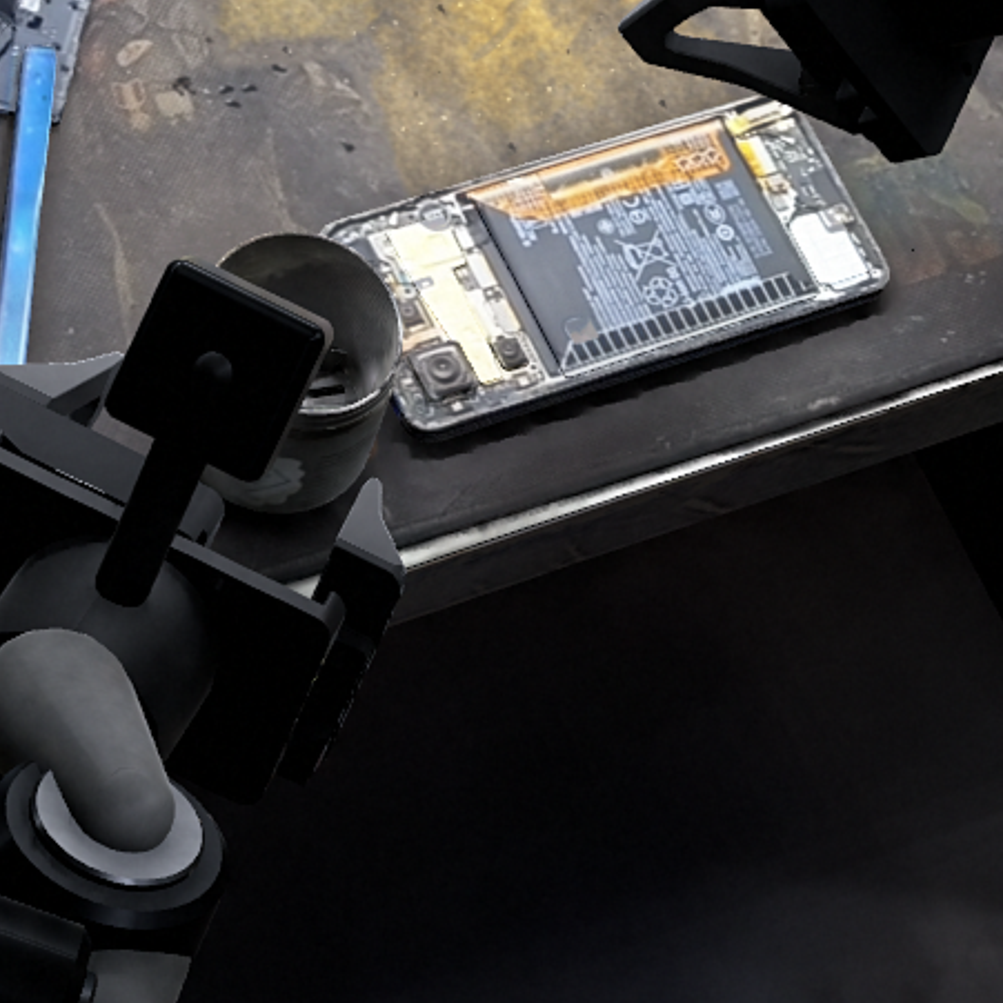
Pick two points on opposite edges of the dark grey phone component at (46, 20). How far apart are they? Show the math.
Real size ≈ 2.0 cm
Opposite edges: (15, 13), (84, 30)
Size in pixels = √((84 - 15)² + (30 - 13)²) = 71 px
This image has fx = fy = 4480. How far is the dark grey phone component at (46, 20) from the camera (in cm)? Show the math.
Depth = focal length · real size / size in pixels = 4480 · 2.0 / 71 = 126.2 cm
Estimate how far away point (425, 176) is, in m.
1.315
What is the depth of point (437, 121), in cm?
132.5
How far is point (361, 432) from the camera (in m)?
1.221
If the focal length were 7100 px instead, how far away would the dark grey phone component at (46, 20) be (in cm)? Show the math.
Depth = focal length · real size / size in pixels = 7100 · 2.0 / 71 = 200.0 cm
